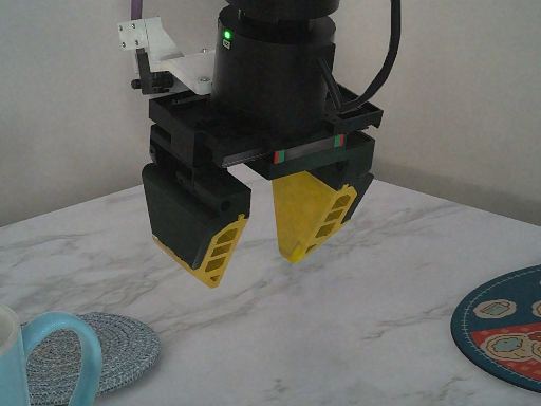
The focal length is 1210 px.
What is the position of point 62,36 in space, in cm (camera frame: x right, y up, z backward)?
(-15.9, 12.7, -92.9)

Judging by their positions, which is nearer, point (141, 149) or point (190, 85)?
point (190, 85)

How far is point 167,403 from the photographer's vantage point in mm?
629

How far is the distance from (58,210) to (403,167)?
29.4 cm

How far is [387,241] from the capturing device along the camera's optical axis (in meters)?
0.821

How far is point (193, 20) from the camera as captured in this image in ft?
3.296

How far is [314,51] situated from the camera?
0.559 m

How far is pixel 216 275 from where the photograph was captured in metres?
0.621

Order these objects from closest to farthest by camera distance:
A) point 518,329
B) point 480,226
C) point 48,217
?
point 518,329, point 480,226, point 48,217

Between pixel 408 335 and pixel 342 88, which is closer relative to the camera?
pixel 342 88

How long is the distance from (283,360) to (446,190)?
14.58 inches

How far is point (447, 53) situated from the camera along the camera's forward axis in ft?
3.130

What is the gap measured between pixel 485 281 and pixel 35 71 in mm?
386

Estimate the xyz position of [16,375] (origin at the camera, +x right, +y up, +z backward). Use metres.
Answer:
(-0.097, -0.066, -0.461)

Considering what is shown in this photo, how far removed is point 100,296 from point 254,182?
0.229 m

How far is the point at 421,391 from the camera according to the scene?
0.621 m

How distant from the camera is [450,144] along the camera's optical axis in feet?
3.209

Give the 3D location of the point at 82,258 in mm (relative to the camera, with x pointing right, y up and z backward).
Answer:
(-129, -38, -832)

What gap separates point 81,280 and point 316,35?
0.970 feet

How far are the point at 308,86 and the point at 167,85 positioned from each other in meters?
0.102

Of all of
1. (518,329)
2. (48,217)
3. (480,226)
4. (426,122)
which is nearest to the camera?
(518,329)

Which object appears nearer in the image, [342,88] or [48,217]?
[342,88]

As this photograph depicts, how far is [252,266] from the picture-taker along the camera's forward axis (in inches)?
31.32
